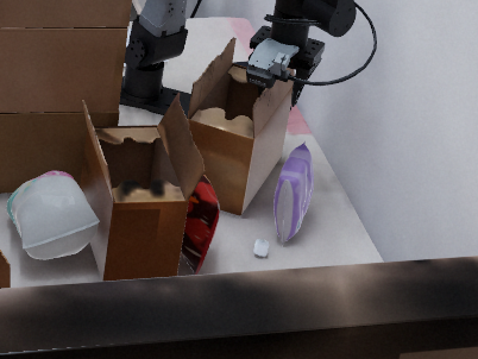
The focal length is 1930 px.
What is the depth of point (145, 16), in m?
3.087
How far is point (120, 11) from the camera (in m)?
2.786
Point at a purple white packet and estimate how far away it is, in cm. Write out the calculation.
Position in the image: (291, 189)
Endpoints: (280, 239), (306, 146)
Apparent span = √((306 − 280)² + (239 − 146)²) = 97 px
True span ≈ 15.2 cm
Depth = focal length × true span / apparent span = 1930 × 15.2 / 97 = 302.4 cm
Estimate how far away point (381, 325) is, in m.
2.050
